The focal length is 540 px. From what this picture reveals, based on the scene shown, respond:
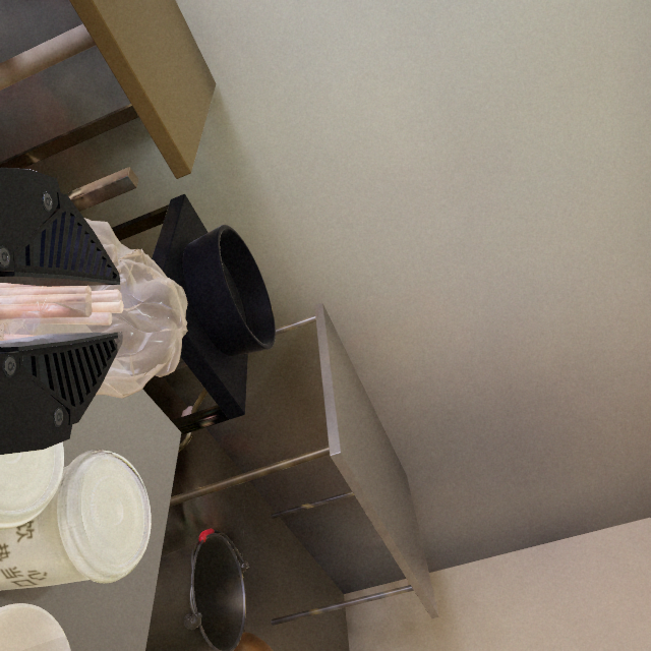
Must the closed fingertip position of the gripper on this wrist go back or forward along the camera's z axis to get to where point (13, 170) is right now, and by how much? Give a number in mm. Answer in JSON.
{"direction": "back", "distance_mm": 63}

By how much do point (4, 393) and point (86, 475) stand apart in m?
0.232

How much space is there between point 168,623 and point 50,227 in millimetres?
1561

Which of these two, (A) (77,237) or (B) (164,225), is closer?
(A) (77,237)

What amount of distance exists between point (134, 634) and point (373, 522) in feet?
4.595

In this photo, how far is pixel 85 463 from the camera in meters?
0.337

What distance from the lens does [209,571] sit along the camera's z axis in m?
1.712

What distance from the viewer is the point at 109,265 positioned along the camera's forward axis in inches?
7.54

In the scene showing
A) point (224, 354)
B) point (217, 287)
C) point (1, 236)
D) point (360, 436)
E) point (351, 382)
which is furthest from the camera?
point (351, 382)

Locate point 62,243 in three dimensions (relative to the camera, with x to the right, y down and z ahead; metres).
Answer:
(-0.078, -0.024, 0.159)

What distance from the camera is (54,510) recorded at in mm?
319

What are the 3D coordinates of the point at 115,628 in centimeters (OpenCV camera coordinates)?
(-18.0, 25.9, 46.0)

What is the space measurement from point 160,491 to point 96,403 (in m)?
0.129

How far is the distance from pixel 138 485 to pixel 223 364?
41.68 inches

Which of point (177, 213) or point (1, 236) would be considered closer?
point (1, 236)

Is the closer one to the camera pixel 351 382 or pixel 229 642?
pixel 229 642

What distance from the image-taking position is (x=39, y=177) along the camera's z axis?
14.8 centimetres

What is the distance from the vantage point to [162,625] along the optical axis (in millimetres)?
1441

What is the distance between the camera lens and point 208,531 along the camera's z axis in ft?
5.265

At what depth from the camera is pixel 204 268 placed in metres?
1.350

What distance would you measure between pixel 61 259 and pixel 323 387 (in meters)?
1.611

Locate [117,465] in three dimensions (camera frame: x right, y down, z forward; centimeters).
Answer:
(-14.3, 9.6, 36.8)

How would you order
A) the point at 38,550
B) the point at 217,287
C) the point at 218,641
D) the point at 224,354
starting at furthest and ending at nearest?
the point at 218,641 → the point at 224,354 → the point at 217,287 → the point at 38,550

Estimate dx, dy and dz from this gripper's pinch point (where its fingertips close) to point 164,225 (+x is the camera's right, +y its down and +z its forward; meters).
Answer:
(-0.350, -0.267, 1.266)

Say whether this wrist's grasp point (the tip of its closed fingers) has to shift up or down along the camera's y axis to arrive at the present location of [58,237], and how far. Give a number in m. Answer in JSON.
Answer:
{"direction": "up", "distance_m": 0.020}

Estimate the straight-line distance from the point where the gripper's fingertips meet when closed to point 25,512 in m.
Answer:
0.144

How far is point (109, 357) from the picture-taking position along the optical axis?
0.190 meters
